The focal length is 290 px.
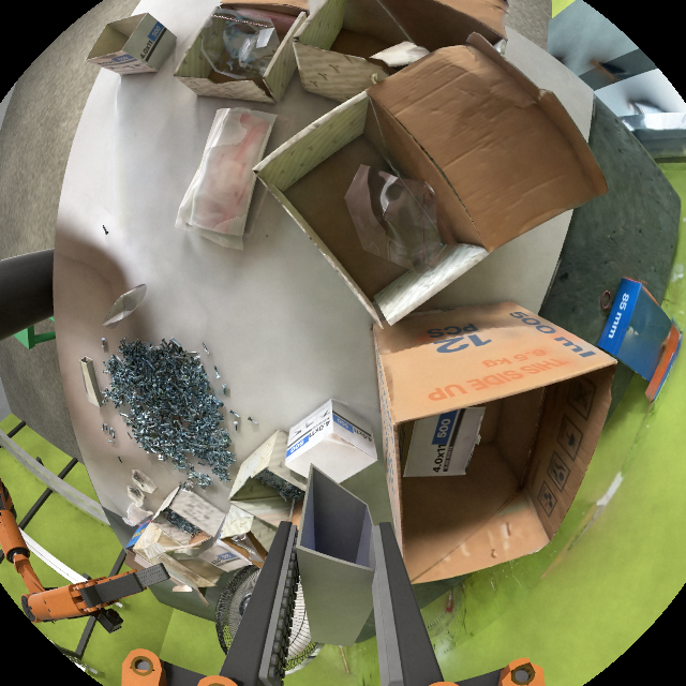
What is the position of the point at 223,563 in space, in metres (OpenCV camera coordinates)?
(-0.279, 0.514, 0.495)

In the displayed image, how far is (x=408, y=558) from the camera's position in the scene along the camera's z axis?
30.1 cm

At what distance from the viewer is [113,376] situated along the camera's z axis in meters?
0.412

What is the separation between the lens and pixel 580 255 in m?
0.353

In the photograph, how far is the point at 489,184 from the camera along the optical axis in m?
0.210

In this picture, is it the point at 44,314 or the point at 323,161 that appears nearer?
the point at 323,161

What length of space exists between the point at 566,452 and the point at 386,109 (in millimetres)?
393

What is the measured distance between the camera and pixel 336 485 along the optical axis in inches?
4.32

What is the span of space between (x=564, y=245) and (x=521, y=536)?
440 millimetres

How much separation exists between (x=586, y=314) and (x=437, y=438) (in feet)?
1.203

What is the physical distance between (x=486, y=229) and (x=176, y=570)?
908mm

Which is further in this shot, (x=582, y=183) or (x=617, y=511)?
(x=617, y=511)

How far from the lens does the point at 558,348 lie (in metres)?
0.206

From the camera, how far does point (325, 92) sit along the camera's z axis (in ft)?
0.864

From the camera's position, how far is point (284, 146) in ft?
0.678

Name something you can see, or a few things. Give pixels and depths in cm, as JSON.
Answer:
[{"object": "white box", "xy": [326, 438], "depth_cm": 35.7}, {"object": "open cardboard box", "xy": [506, 182], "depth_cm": 20.6}, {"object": "empty plastic bag", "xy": [388, 230], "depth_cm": 29.4}, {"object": "large brown cardboard carton", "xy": [558, 412], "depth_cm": 25.9}]

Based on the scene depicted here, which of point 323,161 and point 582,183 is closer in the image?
point 582,183

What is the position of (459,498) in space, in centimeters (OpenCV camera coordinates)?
(17.8, 23.9, 37.3)
